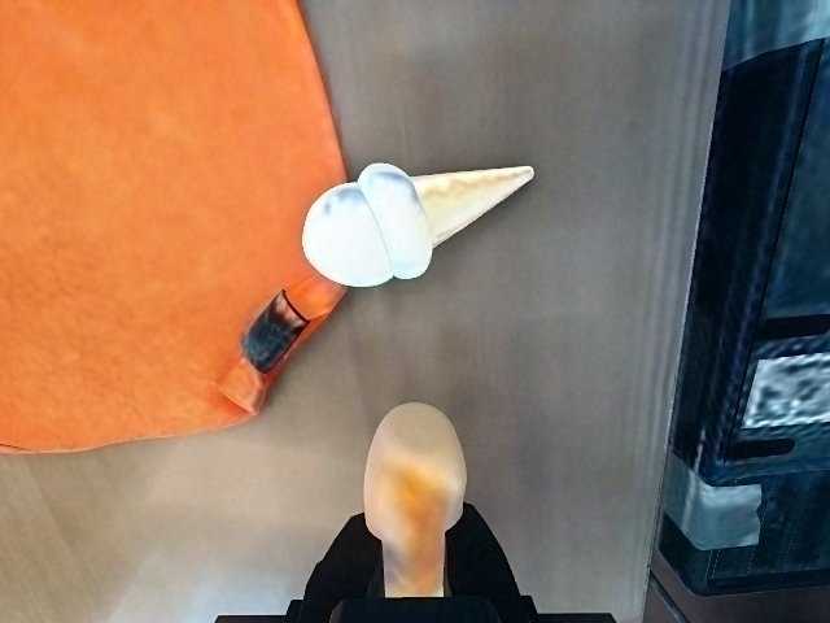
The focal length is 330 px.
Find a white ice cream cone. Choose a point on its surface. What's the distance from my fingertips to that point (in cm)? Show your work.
Where the fingertips would meet: pixel (413, 524), depth ≈ 12.1 cm
White ice cream cone: pixel (396, 227), depth ≈ 10.4 cm
Ahead = object depth - fingertip depth = 10.4 - 12.1 = -1.7 cm
Right of the fingertips ≈ -0.6 cm
Down from the fingertips ≈ -10.6 cm
Total distance = √(ahead² + right² + down²) = √((-1.7)² + (-0.6)² + (-10.6)²) = 10.8 cm
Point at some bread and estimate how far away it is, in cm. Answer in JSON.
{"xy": [402, 487], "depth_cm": 9.4}
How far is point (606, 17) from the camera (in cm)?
12.5
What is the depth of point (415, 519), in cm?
9.5
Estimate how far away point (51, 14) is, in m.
0.117
